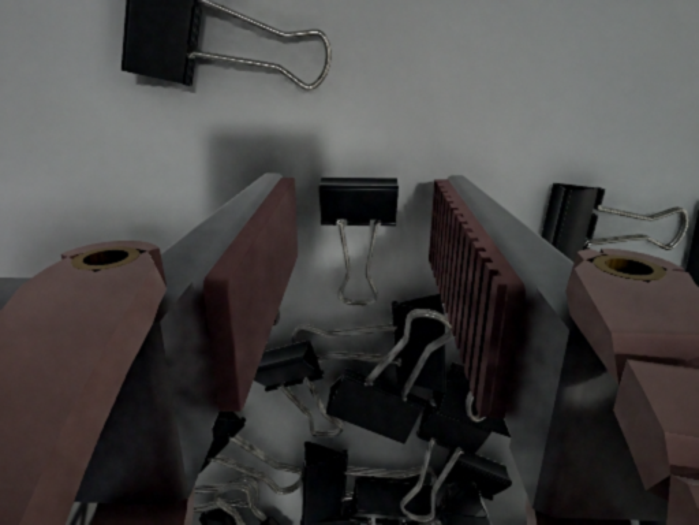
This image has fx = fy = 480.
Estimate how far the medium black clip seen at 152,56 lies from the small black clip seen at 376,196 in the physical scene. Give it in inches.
Best guess: 2.3 in.
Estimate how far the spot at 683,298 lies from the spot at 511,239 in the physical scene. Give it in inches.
Best guess: 1.1 in.
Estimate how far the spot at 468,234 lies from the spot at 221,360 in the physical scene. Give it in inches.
Best guess: 1.5 in.
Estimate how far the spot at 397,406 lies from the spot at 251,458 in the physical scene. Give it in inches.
Best guess: 2.2 in.
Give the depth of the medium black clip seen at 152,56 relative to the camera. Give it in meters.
Close to 0.102 m.
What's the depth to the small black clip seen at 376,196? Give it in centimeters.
That's 11.3 cm.
